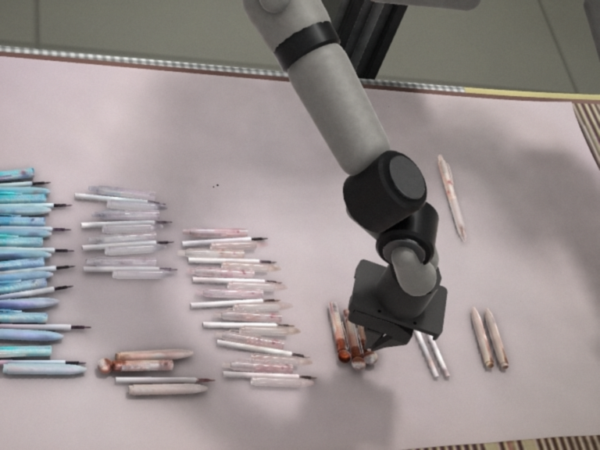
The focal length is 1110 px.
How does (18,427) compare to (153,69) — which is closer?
(18,427)

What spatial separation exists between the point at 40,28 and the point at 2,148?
0.903m

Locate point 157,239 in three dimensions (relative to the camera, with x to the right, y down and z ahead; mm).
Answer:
(-170, 17, 1325)

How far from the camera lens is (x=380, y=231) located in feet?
3.534

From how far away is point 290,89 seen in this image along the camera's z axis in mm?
1548

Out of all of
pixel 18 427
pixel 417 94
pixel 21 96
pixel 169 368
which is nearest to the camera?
pixel 18 427

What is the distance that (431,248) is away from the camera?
1084mm

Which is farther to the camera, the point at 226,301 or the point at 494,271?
the point at 494,271

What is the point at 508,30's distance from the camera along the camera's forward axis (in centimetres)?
259.9

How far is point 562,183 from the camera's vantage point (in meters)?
1.575

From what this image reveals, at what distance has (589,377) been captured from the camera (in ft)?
4.452

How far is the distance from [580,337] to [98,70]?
713 millimetres

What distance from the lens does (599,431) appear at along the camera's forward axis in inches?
51.48

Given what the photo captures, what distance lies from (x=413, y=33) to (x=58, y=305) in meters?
1.466

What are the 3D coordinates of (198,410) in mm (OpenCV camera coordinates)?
(-109, 200, 1198)

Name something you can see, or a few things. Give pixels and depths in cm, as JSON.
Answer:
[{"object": "pen refill", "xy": [110, 269], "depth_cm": 127.3}, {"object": "blue pen barrel", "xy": [5, 209], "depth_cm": 127.8}]

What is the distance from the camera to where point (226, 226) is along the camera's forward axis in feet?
4.481

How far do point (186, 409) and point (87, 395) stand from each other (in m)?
0.106
